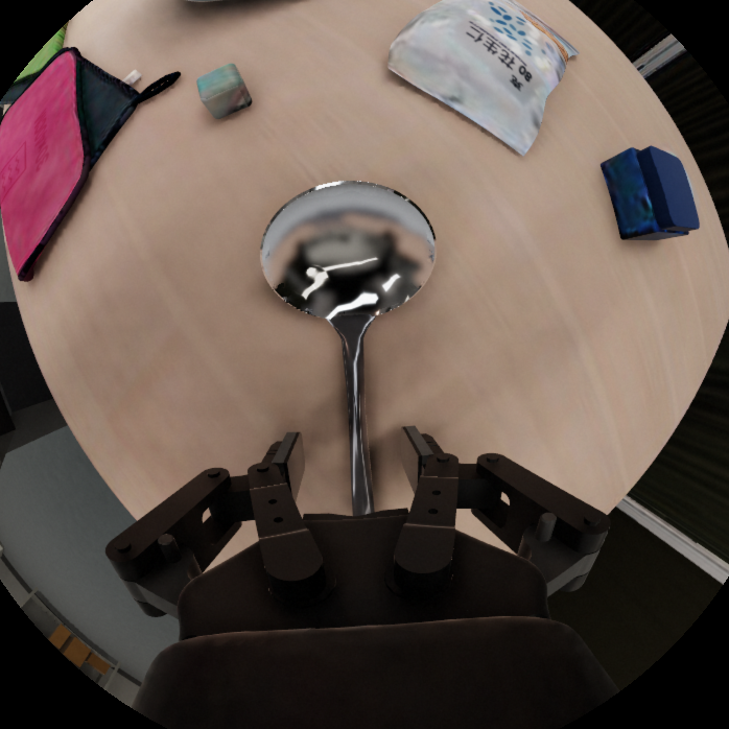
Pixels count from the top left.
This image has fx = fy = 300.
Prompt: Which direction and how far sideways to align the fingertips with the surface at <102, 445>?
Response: left 182 millimeters

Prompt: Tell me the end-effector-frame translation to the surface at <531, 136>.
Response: right 114 millimeters; up 186 millimeters; forward 6 millimeters

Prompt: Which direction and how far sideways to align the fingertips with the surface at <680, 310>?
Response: right 303 millimeters

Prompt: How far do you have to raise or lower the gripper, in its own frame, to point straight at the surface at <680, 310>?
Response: up 81 millimeters

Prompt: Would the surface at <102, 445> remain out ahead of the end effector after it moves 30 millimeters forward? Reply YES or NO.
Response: NO

